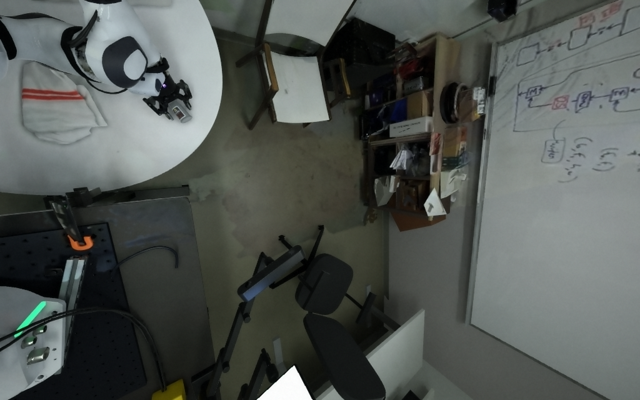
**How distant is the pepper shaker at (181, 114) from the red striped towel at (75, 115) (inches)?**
About 10 in

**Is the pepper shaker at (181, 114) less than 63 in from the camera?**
Yes

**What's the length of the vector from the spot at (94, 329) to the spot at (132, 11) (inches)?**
About 28 in

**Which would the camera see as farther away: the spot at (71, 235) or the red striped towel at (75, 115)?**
The red striped towel at (75, 115)

